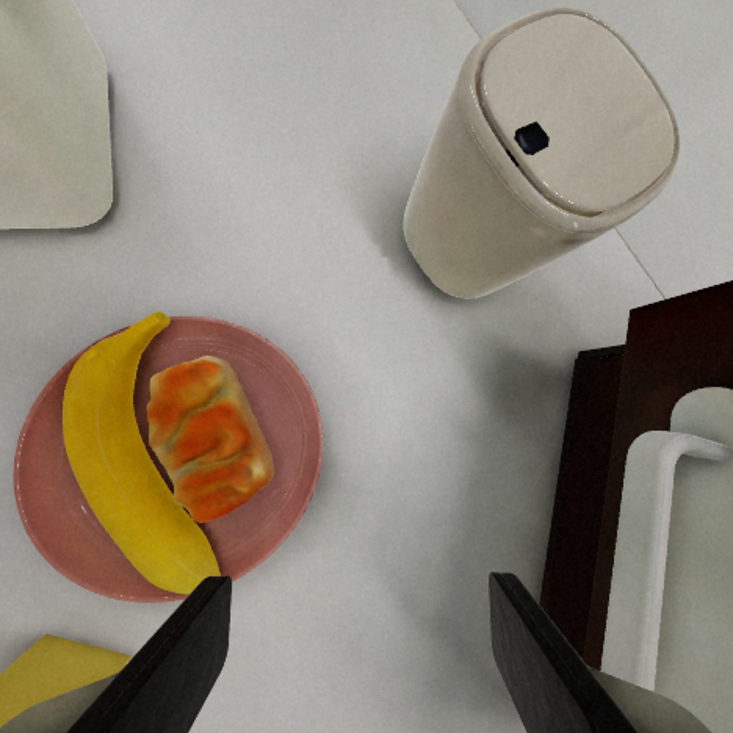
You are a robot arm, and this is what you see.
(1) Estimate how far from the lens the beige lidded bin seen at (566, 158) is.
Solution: 141 mm
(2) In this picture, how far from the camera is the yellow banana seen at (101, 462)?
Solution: 186 mm
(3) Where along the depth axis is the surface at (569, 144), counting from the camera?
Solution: 142 mm
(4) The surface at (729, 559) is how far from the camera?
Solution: 104 mm
